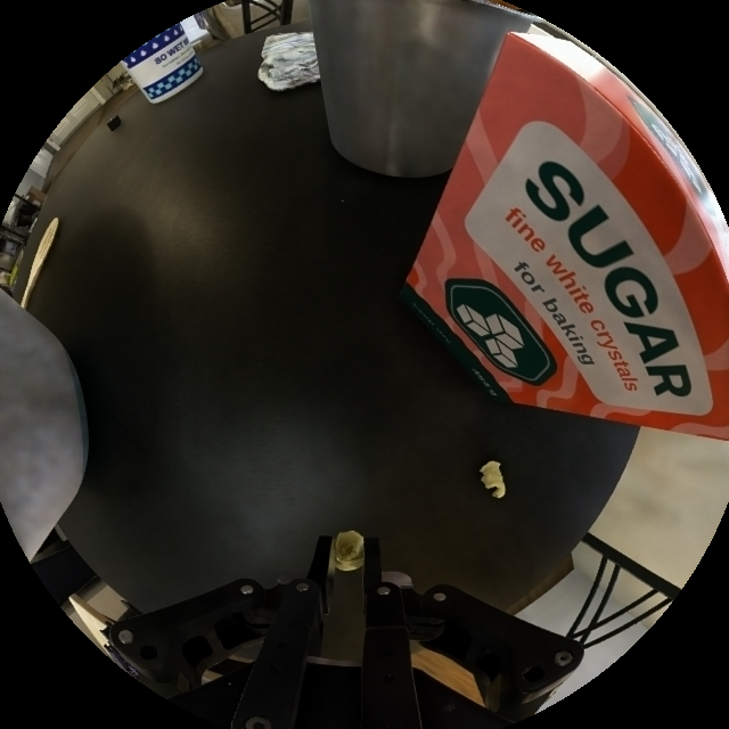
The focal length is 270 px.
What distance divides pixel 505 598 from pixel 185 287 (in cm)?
40.9

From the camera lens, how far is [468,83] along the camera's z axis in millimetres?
83

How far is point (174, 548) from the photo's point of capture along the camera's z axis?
166mm

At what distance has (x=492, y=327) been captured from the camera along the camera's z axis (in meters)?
0.10

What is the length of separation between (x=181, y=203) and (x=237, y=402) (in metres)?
0.20

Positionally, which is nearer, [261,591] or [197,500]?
[261,591]

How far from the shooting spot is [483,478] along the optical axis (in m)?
0.16

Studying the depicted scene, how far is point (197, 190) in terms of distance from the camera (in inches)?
7.09

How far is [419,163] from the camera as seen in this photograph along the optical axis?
0.16 metres

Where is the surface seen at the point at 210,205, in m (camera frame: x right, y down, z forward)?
(-0.135, -0.139, 0.179)

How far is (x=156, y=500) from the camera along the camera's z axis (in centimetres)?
16.8

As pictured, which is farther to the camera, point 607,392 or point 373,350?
point 373,350

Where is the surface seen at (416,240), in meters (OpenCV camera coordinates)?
(0.038, -0.090, 0.179)

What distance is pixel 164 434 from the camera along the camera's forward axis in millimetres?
171

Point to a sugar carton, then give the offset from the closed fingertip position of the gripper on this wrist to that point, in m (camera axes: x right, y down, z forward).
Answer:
(572, 198), offset (0.046, -0.125, -0.079)

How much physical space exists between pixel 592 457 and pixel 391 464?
0.638 feet

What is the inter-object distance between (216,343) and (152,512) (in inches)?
6.99
